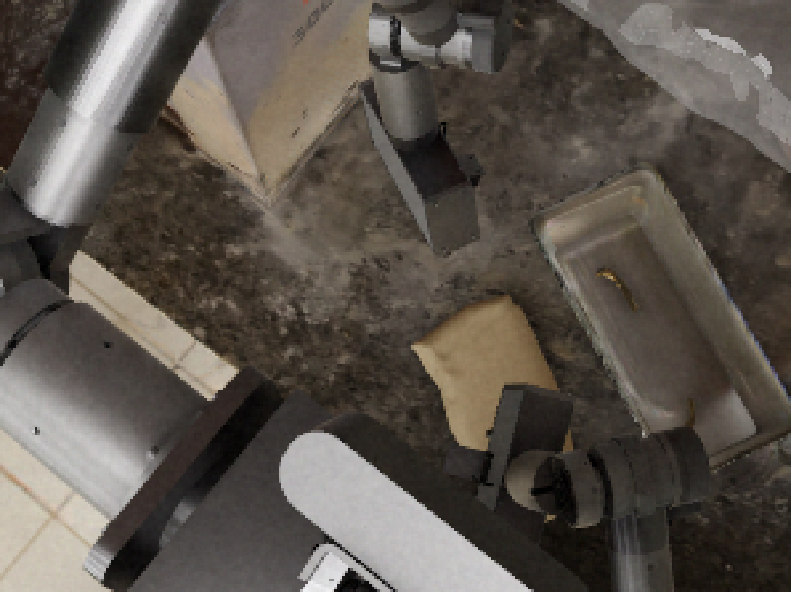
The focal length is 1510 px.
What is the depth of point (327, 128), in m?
1.571
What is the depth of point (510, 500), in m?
1.250
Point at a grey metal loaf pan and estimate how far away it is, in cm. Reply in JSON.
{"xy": [646, 250], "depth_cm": 150.3}
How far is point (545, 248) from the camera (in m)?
1.445
